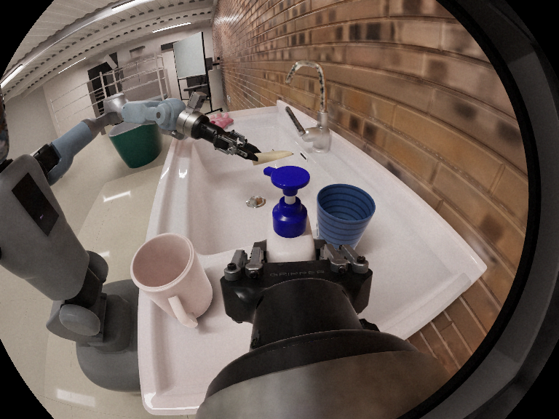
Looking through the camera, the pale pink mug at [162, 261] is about 25 cm away.
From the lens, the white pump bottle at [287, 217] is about 17 cm away.
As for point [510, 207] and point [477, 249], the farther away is point [477, 249].
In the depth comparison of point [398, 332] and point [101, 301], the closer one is point [398, 332].
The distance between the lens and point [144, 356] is 17 cm.
